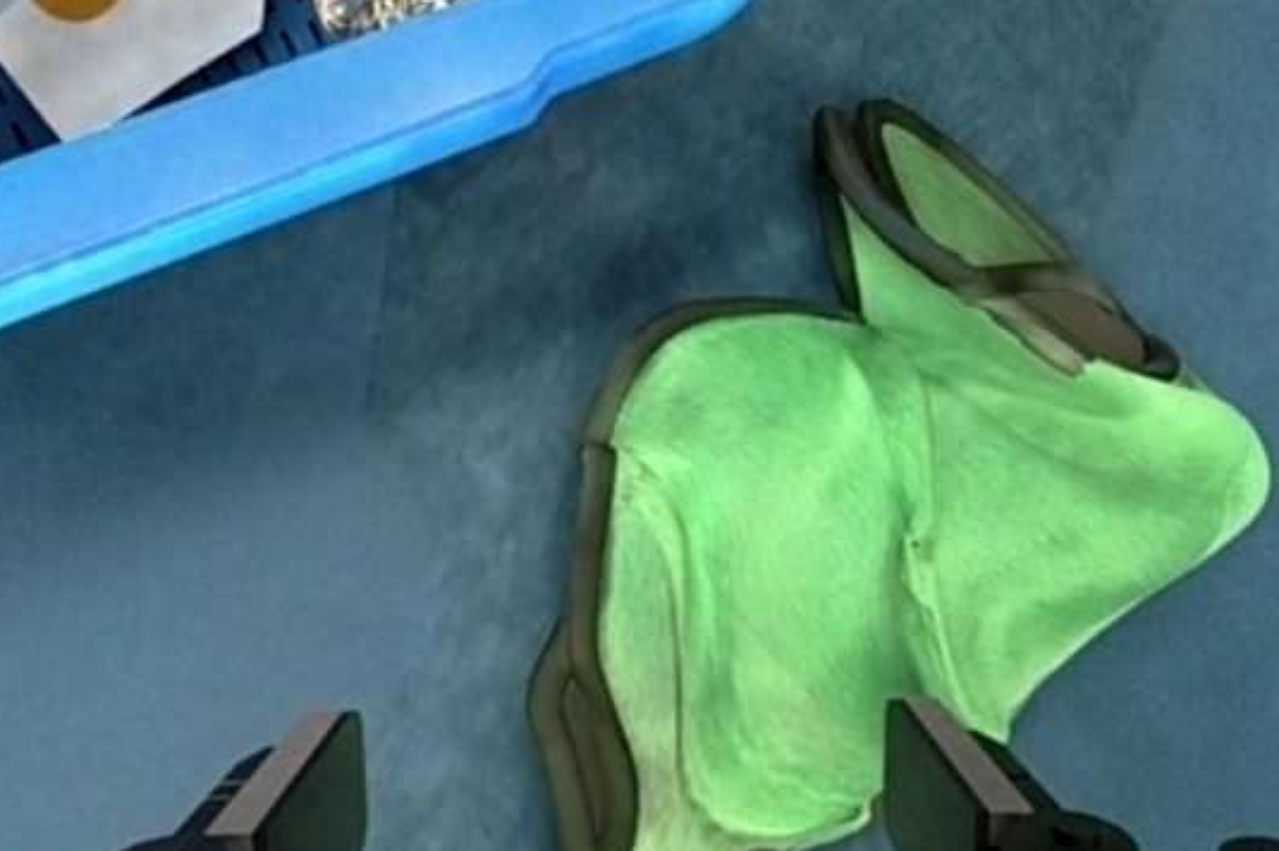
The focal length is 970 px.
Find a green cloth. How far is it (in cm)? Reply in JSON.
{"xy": [732, 479], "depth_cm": 23.0}
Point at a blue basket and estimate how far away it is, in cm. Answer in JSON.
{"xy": [288, 144], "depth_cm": 14.8}
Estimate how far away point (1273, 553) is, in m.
0.307
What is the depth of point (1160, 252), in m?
0.303
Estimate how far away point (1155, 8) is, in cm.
30.7
